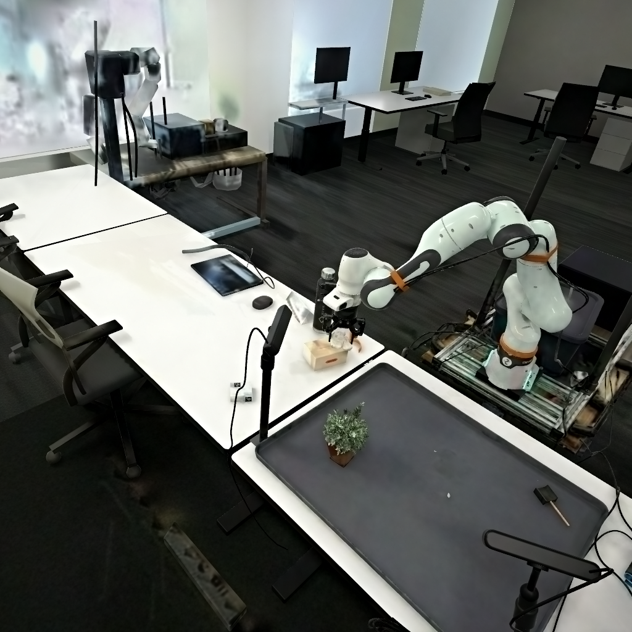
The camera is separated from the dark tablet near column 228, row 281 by 2.2 m.
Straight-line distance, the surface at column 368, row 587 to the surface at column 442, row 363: 0.9 m.
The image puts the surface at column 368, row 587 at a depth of 1.1 m.
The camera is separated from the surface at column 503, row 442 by 1.5 m.
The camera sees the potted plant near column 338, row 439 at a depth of 1.3 m.
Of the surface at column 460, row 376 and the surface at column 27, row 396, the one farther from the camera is the surface at column 27, row 396.
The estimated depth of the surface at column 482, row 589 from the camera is 1.1 m.
